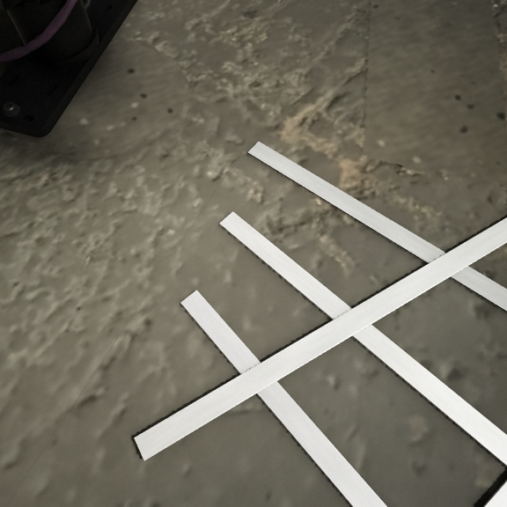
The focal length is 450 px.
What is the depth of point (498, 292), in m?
0.288
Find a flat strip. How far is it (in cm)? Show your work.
Position in the image: (384, 224)
Edges: (252, 147), (437, 258)
Apparent size = sqrt((437 - 252)**2 + (258 - 147)**2) = 216 px
Physical size ~ 15.7 cm
Distance = focal length * physical size / apparent size = 450 * 15.7 / 216 = 32.7 cm
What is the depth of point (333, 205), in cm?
32.8
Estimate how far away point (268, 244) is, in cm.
31.6
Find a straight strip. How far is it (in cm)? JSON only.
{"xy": [476, 244], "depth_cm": 30.2}
